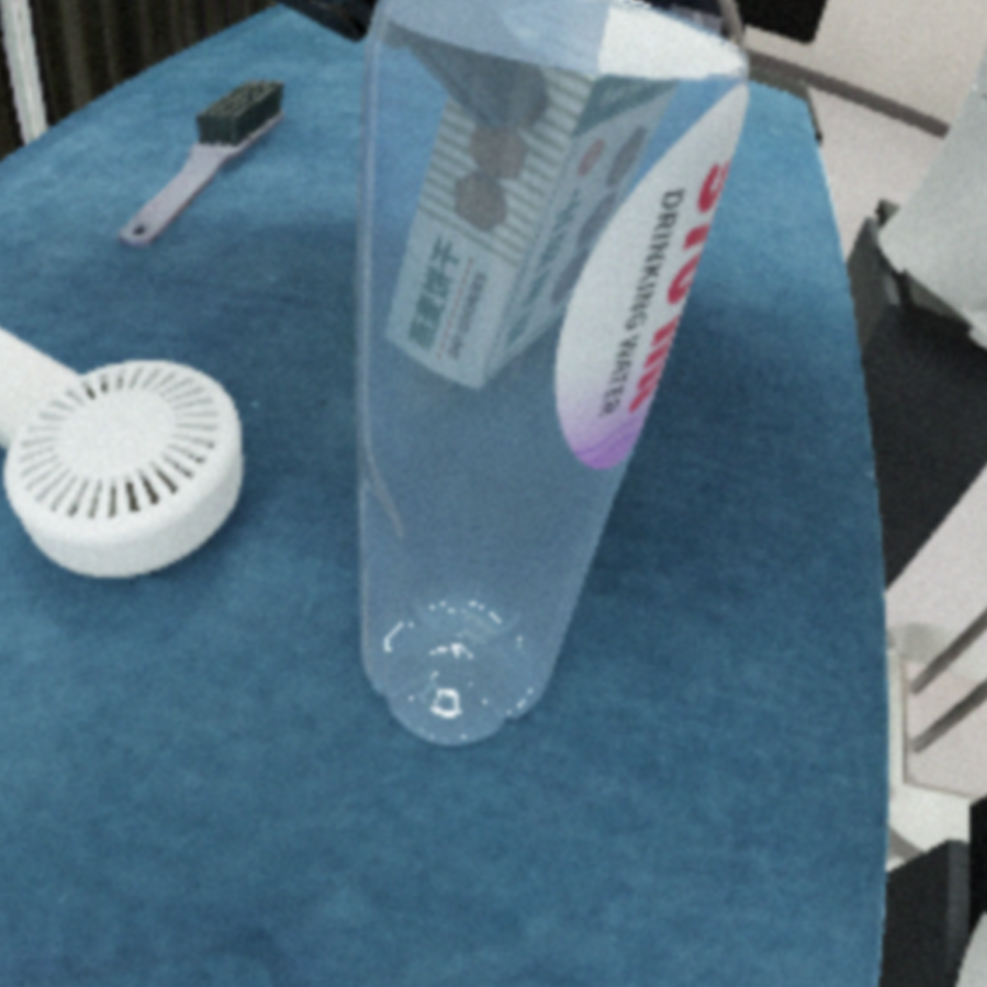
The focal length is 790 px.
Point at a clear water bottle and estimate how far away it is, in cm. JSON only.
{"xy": [488, 82], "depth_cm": 8.7}
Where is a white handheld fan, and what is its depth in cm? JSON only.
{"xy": [134, 442], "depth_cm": 25.6}
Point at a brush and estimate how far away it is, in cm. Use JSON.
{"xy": [218, 141], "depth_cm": 45.6}
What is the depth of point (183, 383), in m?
0.28
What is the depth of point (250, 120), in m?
0.46
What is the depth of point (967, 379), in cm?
48.2
